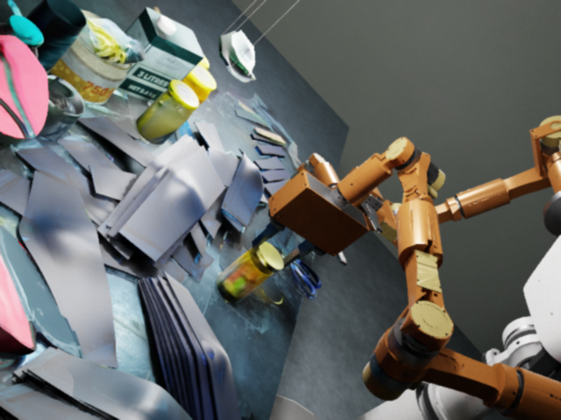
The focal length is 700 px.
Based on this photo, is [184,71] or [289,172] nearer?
[184,71]

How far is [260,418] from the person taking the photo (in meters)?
1.108

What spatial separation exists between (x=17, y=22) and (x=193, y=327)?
55.8 cm

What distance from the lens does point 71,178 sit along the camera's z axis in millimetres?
1102

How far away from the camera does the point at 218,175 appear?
4.391ft

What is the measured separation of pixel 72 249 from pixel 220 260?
373mm

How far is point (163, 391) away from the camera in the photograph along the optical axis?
865 mm

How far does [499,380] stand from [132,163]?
2.438 ft

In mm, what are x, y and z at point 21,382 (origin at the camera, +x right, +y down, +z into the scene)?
(-305, 204, 819)

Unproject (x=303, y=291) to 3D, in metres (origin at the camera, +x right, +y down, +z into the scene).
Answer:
(0.048, 0.171, 1.451)

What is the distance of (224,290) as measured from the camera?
4.013ft

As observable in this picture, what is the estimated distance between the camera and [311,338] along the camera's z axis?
9.403 ft

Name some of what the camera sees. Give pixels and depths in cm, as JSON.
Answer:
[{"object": "yellow jar lid", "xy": [266, 250], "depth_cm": 120.3}]

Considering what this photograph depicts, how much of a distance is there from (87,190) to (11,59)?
0.225 m

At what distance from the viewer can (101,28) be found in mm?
1245

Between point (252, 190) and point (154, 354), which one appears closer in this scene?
point (154, 354)

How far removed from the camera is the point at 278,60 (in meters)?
2.302

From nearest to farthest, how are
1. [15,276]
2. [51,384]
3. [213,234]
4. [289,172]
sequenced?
[51,384] → [15,276] → [213,234] → [289,172]
